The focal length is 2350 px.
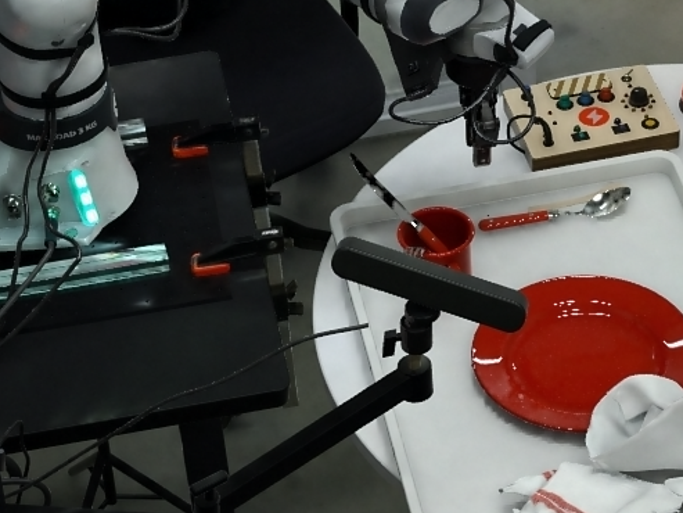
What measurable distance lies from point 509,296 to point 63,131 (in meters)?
0.61

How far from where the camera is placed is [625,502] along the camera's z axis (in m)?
2.50

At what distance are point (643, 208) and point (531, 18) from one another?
1.153 ft

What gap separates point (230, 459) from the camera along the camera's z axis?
3658 millimetres

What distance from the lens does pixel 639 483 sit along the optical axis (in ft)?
8.31

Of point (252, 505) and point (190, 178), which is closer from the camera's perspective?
point (190, 178)

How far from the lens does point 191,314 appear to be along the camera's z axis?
2452mm

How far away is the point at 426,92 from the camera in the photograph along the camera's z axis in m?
2.65

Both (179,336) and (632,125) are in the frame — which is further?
(632,125)

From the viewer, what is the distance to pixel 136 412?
2347 millimetres

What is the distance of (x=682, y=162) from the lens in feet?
9.62

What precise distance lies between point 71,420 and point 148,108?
0.51m

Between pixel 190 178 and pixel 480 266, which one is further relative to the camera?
pixel 480 266

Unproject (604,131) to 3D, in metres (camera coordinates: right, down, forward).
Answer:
(0.335, -0.160, 2.994)

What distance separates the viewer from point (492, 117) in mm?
2719

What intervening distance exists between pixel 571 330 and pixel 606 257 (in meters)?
0.14

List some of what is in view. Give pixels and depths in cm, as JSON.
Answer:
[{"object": "spoon", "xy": [604, 201], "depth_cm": 291.5}, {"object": "white towel", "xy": [654, 426], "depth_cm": 249.8}]

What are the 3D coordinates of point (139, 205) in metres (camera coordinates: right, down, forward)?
(-0.223, -0.056, 2.581)
